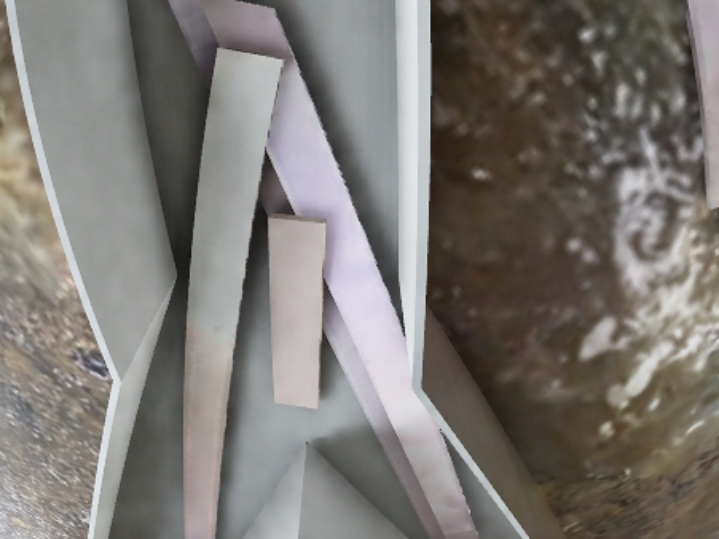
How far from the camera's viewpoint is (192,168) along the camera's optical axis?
0.438 feet

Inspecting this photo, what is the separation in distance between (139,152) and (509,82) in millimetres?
99

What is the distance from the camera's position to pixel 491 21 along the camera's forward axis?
0.117 m

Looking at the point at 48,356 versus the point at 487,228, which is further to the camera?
the point at 48,356

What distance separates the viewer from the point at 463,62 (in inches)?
4.83

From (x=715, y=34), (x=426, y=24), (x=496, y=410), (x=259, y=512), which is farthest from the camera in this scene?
(x=259, y=512)

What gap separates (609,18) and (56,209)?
140 millimetres

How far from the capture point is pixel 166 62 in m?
0.118

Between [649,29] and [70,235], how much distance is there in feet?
0.496

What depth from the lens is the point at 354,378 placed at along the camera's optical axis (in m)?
0.168

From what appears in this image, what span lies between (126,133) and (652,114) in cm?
14.3

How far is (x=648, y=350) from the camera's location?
0.562ft

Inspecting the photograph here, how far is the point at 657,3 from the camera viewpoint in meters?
0.111

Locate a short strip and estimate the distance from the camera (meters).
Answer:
(710, 48), 0.112 meters

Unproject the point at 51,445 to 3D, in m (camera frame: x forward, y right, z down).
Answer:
(0.202, -0.147, 0.082)

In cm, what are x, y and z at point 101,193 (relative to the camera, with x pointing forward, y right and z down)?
(10.3, -5.7, -1.8)

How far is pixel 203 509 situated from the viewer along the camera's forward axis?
0.685ft

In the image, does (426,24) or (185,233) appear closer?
(426,24)

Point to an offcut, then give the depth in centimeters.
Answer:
(287,243), 13.7 centimeters
